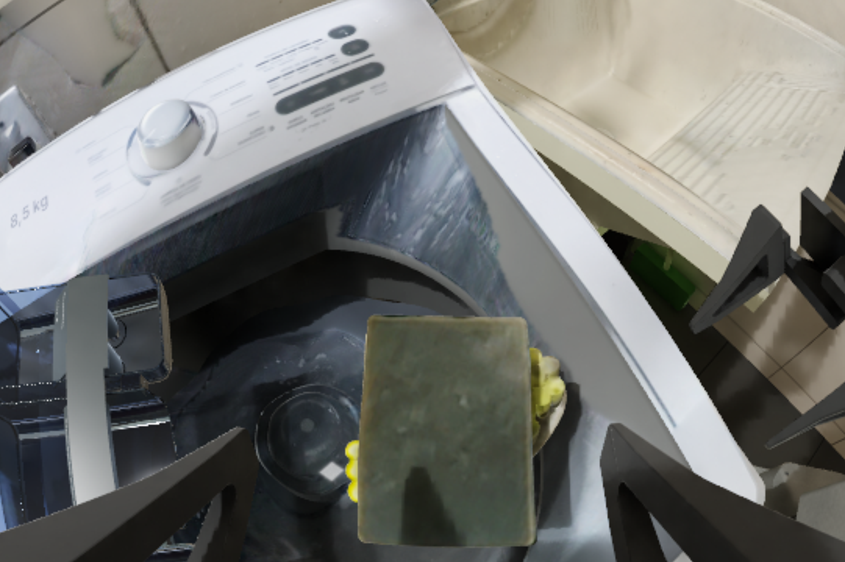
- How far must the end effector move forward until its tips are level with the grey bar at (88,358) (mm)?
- Approximately 101 mm.
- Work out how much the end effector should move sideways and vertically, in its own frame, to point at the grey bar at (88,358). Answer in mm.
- 214 mm to the left and 60 mm down.
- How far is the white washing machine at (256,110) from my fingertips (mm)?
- Approximately 350 mm.
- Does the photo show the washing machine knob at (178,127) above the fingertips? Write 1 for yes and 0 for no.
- 1.
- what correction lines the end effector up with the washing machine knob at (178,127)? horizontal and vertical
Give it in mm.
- 216 mm to the left and 53 mm up.
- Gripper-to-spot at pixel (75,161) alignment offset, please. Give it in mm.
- 351 mm to the left and 33 mm up.
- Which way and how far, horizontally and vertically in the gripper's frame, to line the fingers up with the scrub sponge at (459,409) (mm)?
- 10 mm to the right and 59 mm down.
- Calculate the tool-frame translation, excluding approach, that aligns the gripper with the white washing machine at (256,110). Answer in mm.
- 161 mm to the left and 58 mm up.
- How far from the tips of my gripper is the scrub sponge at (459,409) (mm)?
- Approximately 103 mm.
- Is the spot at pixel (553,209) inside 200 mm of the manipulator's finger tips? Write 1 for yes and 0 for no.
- 0
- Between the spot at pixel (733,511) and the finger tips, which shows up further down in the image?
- The spot at pixel (733,511).
